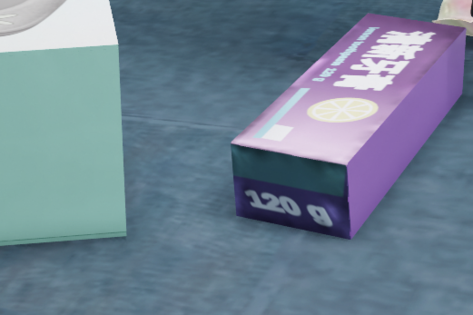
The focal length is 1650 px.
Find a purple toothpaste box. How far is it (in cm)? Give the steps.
Pixel: (365, 103)
Edges: (296, 80), (407, 164)
Span in the image = √((407 − 296)² + (164 − 80)²) = 139 px
Real span ≈ 6.8 cm
Distance = focal length × real span ÷ span in the image = 1650 × 6.8 ÷ 139 = 80.7 cm
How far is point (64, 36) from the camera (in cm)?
73.3
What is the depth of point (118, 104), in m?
0.734
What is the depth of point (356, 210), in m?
0.752
